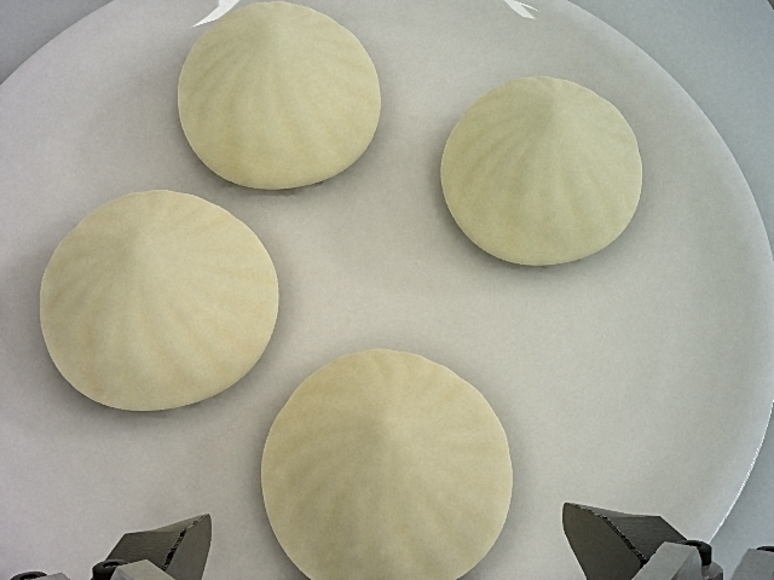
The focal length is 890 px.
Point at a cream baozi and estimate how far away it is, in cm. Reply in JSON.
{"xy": [350, 470], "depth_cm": 26.1}
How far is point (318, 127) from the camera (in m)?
0.339
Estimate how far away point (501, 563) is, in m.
0.290
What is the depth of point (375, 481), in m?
0.259
